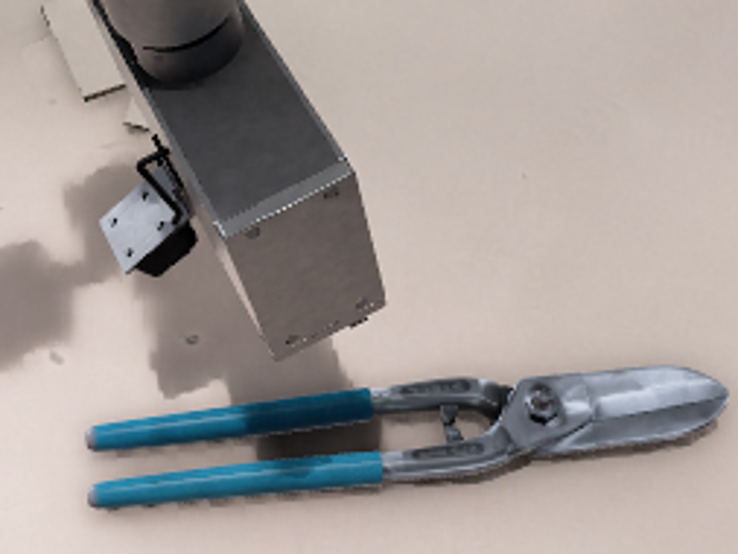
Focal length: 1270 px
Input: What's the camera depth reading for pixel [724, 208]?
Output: ~64.5cm
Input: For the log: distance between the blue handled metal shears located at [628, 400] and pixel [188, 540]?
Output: ~19.9cm
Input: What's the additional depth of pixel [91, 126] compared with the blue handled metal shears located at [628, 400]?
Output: ~8.6cm
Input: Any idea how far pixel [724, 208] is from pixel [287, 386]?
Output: ~24.1cm
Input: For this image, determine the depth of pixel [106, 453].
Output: ~55.3cm
